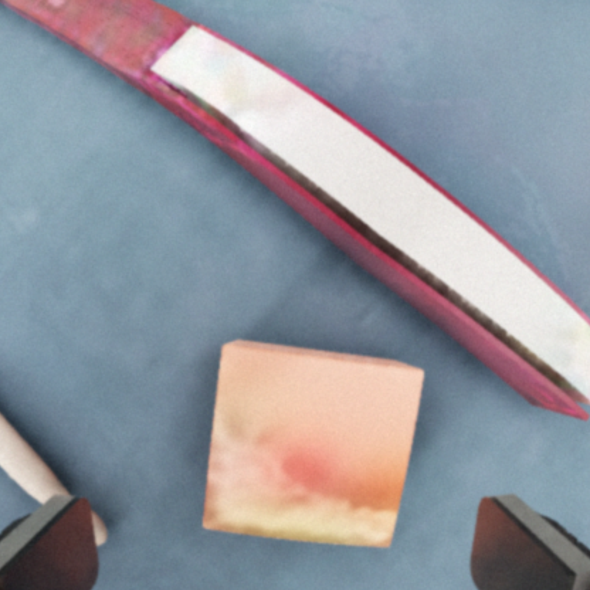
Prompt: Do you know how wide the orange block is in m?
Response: 0.057 m.

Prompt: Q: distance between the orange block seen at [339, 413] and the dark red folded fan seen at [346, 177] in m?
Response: 0.071 m.

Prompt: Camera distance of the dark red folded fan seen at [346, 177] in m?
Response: 0.138 m.

